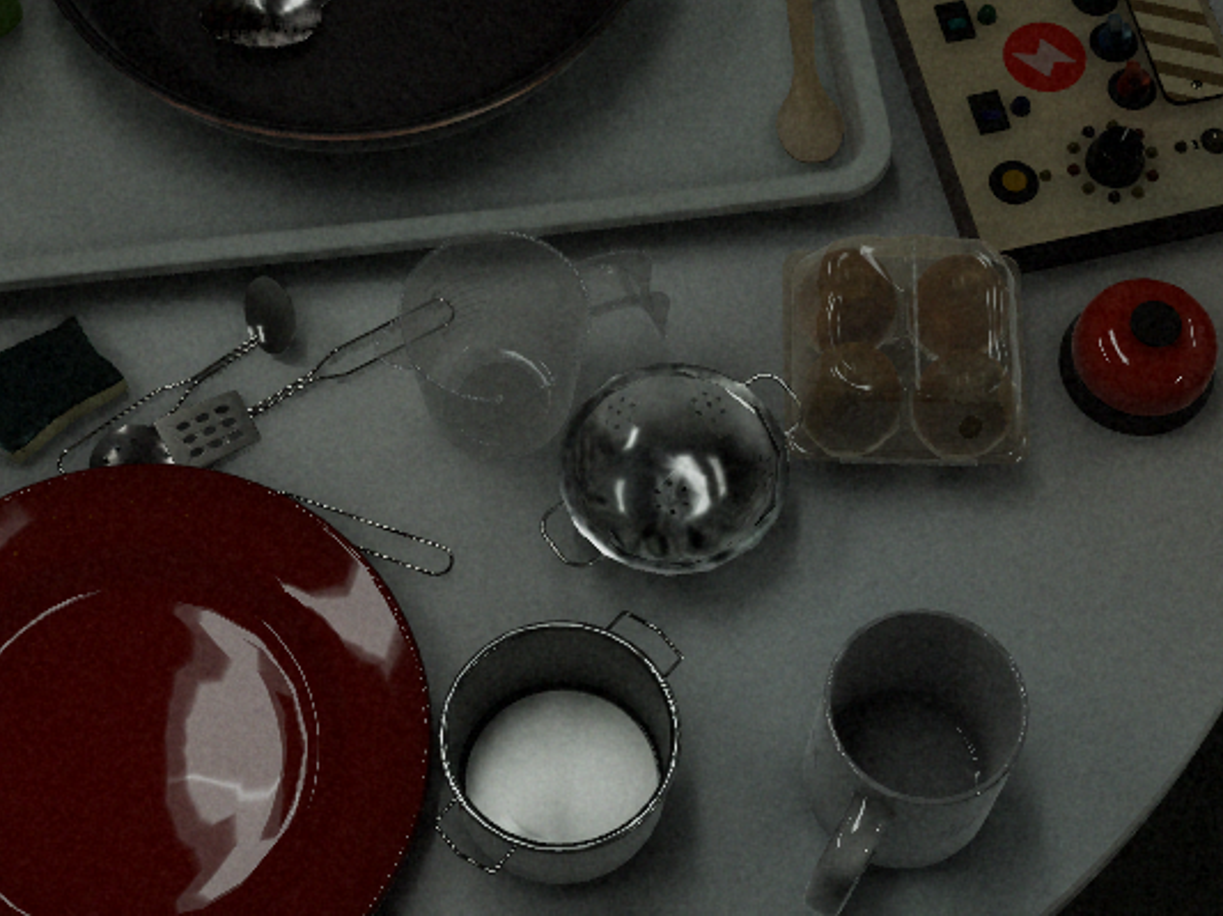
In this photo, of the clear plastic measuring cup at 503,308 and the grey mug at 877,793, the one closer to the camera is the grey mug.
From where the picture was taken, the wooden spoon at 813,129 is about 115 centimetres away.
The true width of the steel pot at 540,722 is 10 centimetres.
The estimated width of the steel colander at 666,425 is 10 centimetres.
